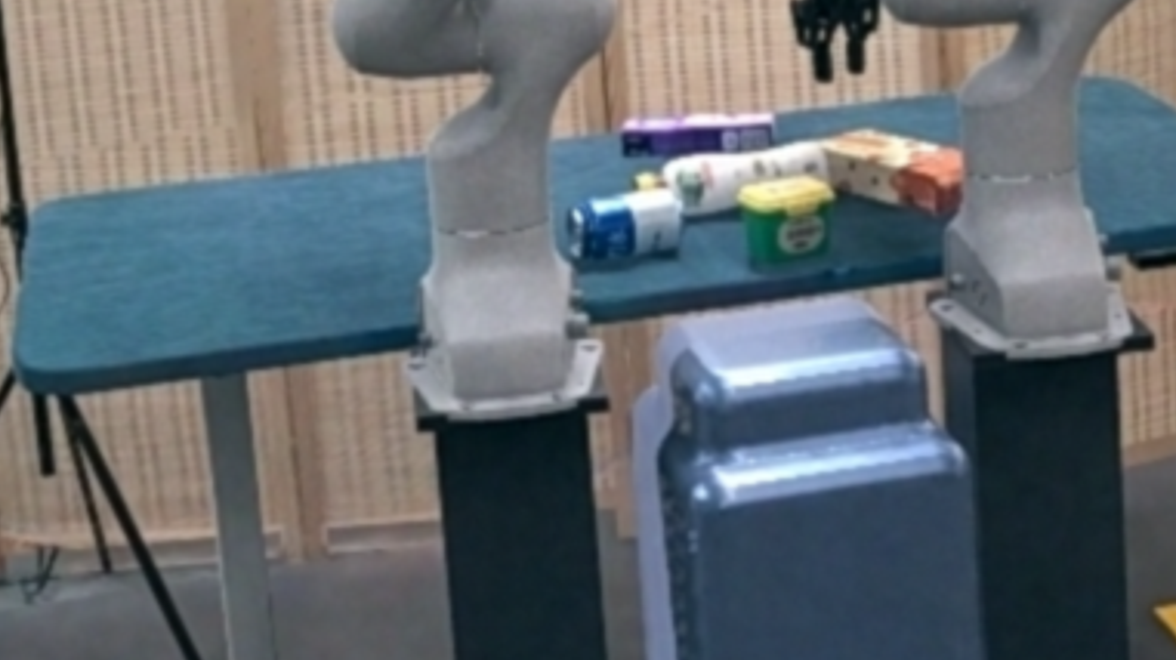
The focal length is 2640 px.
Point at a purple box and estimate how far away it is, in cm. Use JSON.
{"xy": [745, 134], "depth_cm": 320.9}
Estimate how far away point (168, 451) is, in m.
3.94
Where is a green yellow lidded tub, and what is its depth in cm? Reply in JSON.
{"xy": [794, 223], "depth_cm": 273.2}
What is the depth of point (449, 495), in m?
2.40
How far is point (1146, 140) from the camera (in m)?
3.16
